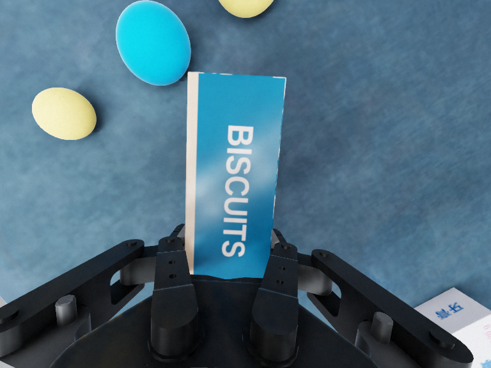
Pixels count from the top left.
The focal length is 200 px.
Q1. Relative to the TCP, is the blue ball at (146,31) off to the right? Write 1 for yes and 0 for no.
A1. 0

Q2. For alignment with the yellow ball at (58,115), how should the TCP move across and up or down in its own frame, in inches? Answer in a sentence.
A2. The alignment correction needed for the yellow ball at (58,115) in the gripper's own frame is 5.9 inches to the left and 3.6 inches up.

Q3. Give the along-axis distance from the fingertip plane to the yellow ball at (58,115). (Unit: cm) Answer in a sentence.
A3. The remaining forward travel before the fingers are even with the yellow ball at (58,115) is 4.2 centimeters.

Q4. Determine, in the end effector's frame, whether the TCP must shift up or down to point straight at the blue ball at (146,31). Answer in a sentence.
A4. In the gripper frame, pointing straight at the blue ball at (146,31) requires the gripper to move up.

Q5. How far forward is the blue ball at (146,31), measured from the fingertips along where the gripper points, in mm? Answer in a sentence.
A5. Depth-wise, along the approach, the blue ball at (146,31) lies in front of the fingers by 25 millimeters.

